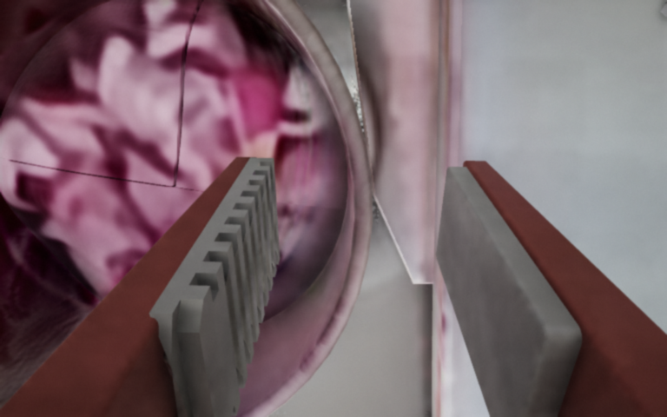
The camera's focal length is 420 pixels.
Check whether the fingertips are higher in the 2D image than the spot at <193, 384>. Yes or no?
yes
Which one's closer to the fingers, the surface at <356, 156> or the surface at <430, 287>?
the surface at <356, 156>
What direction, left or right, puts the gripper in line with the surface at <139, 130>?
left
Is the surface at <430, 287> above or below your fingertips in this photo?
below
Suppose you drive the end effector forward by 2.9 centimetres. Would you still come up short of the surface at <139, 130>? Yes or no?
yes
